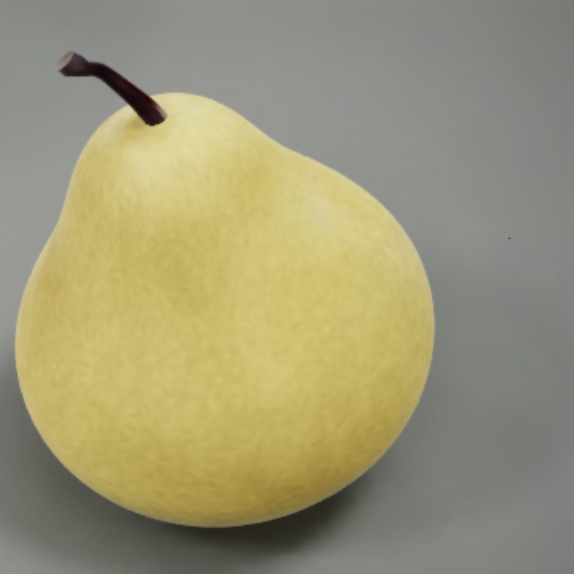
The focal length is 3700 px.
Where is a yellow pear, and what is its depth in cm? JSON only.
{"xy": [214, 300], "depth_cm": 63.1}
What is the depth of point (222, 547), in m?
0.671
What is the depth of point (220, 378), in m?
0.635
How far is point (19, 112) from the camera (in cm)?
76.1
